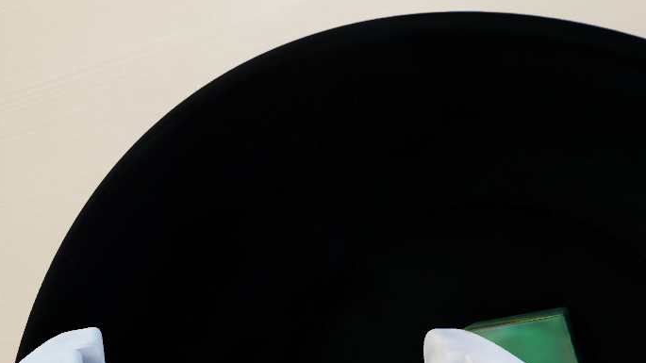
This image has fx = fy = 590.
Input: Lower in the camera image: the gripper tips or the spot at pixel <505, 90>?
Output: The gripper tips are lower in the camera image.
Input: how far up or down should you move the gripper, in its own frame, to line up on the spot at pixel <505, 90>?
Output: Move 29 mm up.
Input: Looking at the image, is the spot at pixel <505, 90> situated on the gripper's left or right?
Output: Right, no doubt.
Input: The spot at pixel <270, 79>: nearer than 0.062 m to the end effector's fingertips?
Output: Yes
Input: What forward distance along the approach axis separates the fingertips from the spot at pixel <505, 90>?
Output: Around 15 mm to go.
